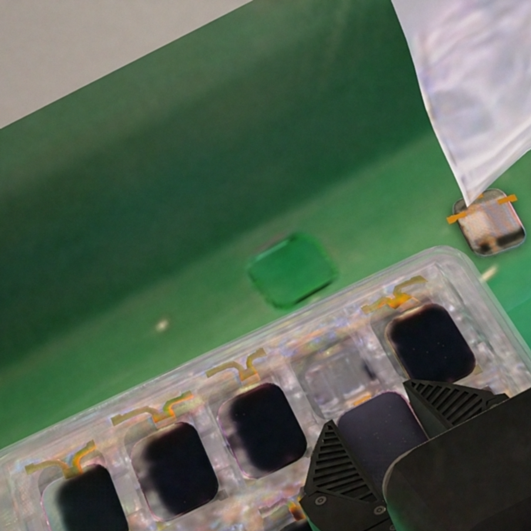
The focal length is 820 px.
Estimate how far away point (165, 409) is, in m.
0.424
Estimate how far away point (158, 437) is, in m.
0.420
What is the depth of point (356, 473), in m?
0.329
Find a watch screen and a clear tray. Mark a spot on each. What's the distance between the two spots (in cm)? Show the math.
Watch screen: at (90, 490), depth ≈ 41.1 cm
Clear tray: at (304, 359), depth ≈ 43.2 cm
Difference in the image plane ≈ 12.6 cm
Depth difference = 43.2 − 41.1 = 2.1 cm
Straight-line distance = √(difference in the image plane² + depth difference²) = √(12.6² + 2.1²) = 12.8 cm
